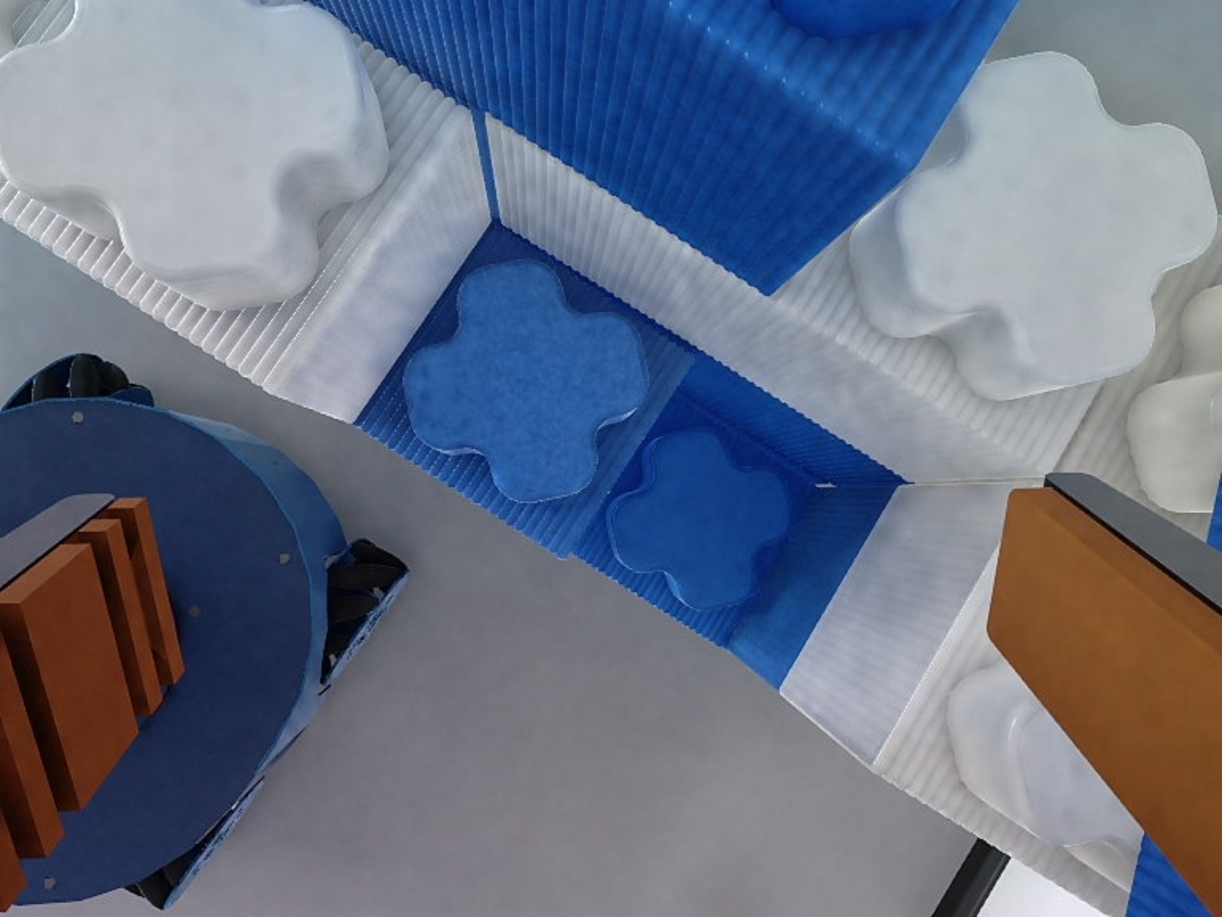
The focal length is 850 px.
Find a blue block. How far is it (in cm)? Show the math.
Position in the image: (508, 338)
Edge pixels: (421, 322), (628, 460)
Apparent size = √((628 − 421)² + (460 − 322)²) = 249 px
True size ≈ 15.1 cm
Distance = focal length × true size / apparent size = 850 × 15.1 / 249 = 51.5 cm
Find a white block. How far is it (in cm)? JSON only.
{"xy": [957, 298], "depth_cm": 33.4}
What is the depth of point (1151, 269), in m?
0.34
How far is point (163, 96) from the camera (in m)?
0.31
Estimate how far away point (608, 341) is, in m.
0.47
